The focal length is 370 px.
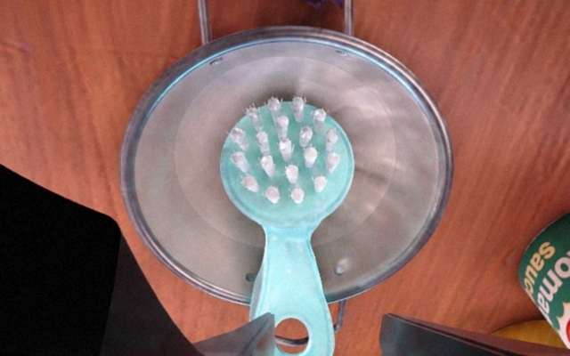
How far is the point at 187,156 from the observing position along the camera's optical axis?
0.129 m

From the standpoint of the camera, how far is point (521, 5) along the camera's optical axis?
0.116 meters

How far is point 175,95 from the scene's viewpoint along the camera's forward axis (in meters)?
0.106

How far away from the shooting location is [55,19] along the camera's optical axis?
113 millimetres

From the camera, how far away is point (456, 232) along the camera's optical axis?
16.2 cm

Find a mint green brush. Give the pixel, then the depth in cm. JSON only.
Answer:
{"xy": [281, 194], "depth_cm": 11.4}

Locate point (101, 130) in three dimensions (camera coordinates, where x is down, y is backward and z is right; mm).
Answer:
(-17, -131, -64)

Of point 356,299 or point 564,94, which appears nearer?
point 564,94

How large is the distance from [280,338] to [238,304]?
3.6 cm

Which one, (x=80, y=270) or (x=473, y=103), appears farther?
(x=473, y=103)

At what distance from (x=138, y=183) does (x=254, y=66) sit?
0.050 m

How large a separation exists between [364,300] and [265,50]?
0.131 meters

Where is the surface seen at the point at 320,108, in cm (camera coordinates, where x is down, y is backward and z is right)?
(-2.4, -12.9, 1.2)

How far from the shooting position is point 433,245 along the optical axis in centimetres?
16.5

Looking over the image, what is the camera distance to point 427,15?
116mm

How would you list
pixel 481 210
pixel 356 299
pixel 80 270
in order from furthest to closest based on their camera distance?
pixel 356 299 → pixel 481 210 → pixel 80 270

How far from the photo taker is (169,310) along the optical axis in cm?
18.0

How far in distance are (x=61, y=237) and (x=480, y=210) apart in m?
0.167
